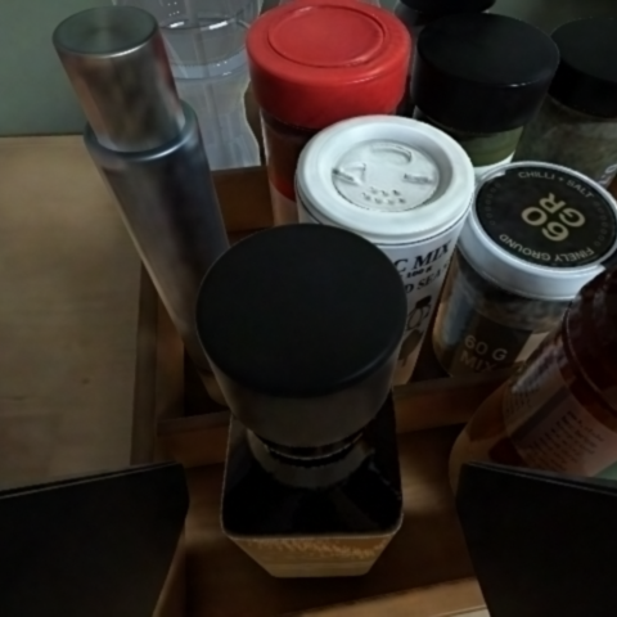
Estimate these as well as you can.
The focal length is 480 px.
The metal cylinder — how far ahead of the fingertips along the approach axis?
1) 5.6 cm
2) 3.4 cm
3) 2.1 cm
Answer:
2) 3.4 cm
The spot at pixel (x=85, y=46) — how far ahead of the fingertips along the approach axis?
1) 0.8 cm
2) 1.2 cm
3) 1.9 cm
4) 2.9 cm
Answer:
4) 2.9 cm
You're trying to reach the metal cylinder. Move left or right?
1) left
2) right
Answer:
1) left
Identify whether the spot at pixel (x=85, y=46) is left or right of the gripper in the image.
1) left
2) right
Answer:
1) left
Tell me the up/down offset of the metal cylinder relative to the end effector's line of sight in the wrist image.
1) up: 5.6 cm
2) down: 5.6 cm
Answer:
1) up: 5.6 cm
